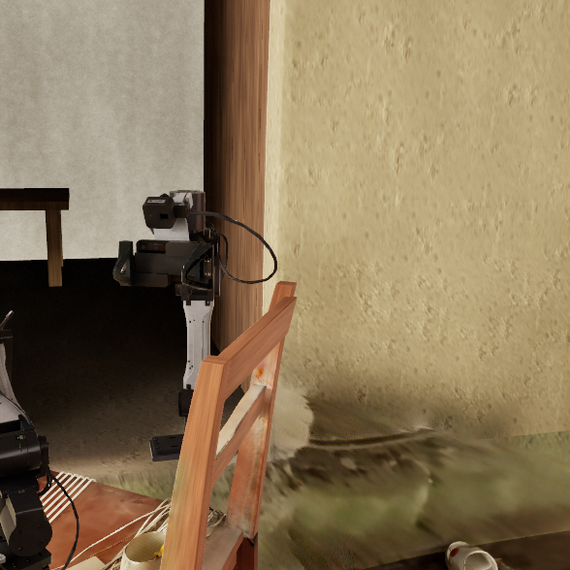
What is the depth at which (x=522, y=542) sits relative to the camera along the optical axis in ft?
6.570

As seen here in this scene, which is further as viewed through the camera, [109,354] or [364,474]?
[109,354]

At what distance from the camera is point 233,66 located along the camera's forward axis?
6.887 ft

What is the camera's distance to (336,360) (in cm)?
174.4

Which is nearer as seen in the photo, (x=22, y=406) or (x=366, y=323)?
(x=366, y=323)

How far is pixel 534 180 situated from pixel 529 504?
0.930m

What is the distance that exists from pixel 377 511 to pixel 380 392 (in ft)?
1.102

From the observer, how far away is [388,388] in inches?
71.29

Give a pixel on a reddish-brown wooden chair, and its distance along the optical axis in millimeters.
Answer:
[183, 554], 867 millimeters

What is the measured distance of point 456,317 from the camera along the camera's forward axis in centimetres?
181.3

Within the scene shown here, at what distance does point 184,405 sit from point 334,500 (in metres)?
0.594

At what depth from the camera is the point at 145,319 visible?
2879 millimetres

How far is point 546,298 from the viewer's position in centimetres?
187.2

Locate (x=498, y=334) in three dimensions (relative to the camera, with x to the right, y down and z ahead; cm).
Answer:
(57.2, 13.4, 185.8)

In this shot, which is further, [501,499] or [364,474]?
[501,499]

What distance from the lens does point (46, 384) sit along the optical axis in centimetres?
215.6

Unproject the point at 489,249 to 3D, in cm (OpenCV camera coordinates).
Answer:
(52.7, -9.1, 179.4)

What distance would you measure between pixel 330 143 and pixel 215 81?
2.970ft
